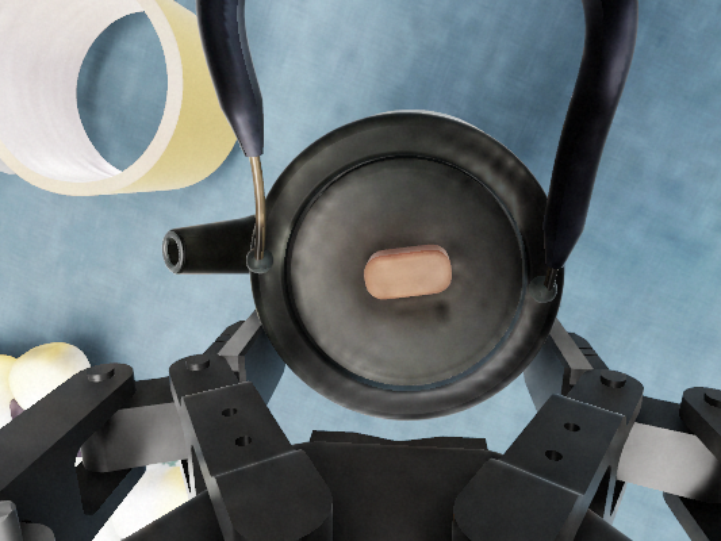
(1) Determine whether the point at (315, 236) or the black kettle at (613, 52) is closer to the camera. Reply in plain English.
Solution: Of the point at (315, 236) and the black kettle at (613, 52), the lower depth value goes to the black kettle at (613, 52).
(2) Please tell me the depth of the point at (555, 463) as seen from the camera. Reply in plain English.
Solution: Seen from the camera, the point at (555, 463) lies at a depth of 0.071 metres.
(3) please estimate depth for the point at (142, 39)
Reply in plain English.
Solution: From where the picture was taken, the point at (142, 39) is about 0.266 metres away.
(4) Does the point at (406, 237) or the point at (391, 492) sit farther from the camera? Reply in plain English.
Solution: For the point at (406, 237) versus the point at (391, 492), the deeper object is the point at (406, 237).
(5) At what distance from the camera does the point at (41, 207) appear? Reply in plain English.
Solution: The distance from the camera to the point at (41, 207) is 0.291 metres.
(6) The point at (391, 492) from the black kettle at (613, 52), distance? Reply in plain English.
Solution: The direct distance between the point at (391, 492) and the black kettle at (613, 52) works out to 0.081 metres.
